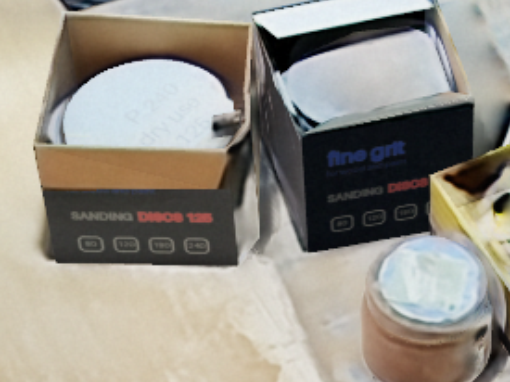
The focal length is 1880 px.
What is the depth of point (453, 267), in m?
1.22
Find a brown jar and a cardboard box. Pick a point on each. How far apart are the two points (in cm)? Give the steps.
Brown jar: pixel (429, 362), depth ≈ 120.2 cm
Cardboard box: pixel (171, 190), depth ≈ 124.6 cm
Difference in the image plane ≈ 20.4 cm
Depth difference = 124.6 - 120.2 = 4.4 cm
Straight-line distance = √(difference in the image plane² + depth difference²) = √(20.4² + 4.4²) = 20.9 cm
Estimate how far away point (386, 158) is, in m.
1.27
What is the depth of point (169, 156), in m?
1.23
